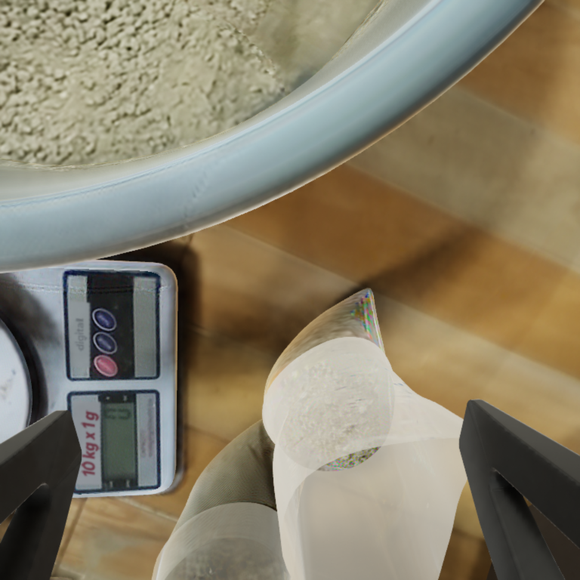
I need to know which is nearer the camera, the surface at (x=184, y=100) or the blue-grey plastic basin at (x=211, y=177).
The blue-grey plastic basin at (x=211, y=177)

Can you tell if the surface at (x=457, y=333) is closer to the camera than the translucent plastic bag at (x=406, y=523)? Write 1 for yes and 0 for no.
0

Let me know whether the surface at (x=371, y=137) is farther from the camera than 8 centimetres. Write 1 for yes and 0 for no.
1

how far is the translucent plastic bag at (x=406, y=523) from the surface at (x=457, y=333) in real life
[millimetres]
Approximately 152 millimetres

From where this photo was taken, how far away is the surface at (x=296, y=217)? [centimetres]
Approximately 29.3 centimetres

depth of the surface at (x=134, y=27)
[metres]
Approximately 0.217 metres

